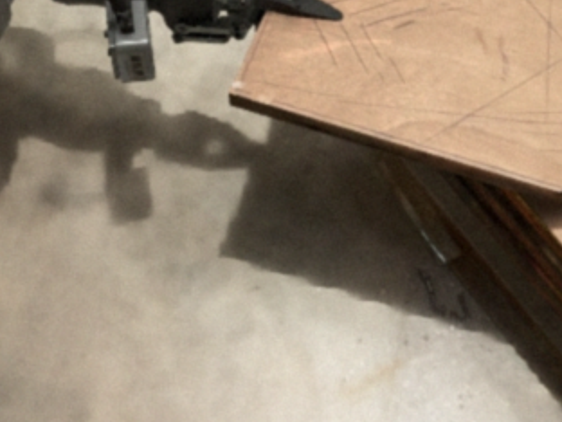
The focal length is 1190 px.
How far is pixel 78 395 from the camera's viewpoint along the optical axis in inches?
34.15

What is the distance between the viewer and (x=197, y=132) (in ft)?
3.173

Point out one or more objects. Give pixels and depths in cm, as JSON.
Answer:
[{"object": "wooden board", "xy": [393, 89], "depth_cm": 78.2}]

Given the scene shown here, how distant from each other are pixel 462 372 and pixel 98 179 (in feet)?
1.050

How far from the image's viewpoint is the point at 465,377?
86.6 centimetres

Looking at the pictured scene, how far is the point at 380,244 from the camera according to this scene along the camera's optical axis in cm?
91.8

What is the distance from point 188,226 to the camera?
0.928m

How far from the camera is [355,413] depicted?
33.68 inches

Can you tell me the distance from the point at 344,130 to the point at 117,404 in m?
0.263

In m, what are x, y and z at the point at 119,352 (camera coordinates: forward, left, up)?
(0.882, 0.116, -0.103)

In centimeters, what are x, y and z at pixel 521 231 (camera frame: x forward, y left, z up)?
(80.1, -16.3, -1.4)

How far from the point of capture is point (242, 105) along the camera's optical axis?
2.578 ft

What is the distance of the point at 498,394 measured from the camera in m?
0.859

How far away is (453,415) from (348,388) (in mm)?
78

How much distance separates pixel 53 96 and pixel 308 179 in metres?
0.220
